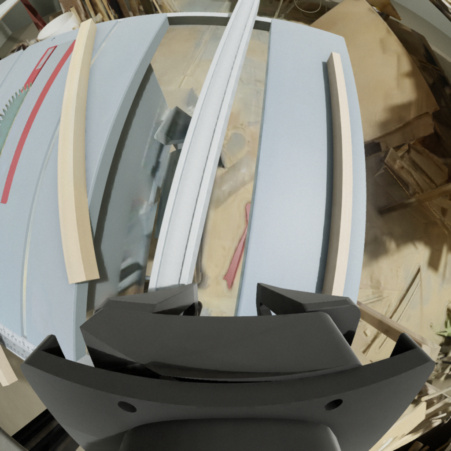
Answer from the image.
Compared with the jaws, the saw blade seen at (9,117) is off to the left.
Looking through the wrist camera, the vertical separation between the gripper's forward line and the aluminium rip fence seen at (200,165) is 0.08 metres up.
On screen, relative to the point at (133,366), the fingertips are higher.
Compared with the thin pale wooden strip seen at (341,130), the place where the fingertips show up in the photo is lower.
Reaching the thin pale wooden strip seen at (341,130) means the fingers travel 0.13 metres right, 0.13 metres up and 0.11 metres forward.
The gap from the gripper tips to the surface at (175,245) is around 0.06 metres.
